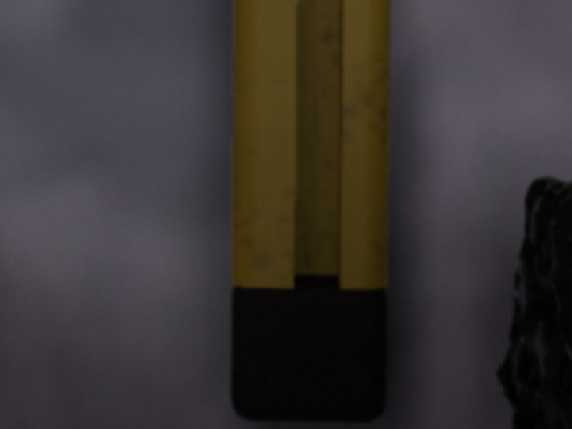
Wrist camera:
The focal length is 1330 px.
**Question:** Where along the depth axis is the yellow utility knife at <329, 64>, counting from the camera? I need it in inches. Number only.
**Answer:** 4.7

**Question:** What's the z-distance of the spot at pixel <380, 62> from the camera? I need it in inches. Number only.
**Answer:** 4.6

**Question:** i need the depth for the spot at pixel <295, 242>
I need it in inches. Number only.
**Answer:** 4.7

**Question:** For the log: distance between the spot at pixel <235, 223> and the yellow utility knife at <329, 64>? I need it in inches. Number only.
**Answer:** 0.6

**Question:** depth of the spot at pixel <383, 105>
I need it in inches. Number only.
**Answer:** 4.6

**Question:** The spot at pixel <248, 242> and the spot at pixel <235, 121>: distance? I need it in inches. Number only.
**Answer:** 0.4

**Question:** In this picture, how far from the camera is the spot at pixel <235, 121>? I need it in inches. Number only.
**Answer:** 4.6

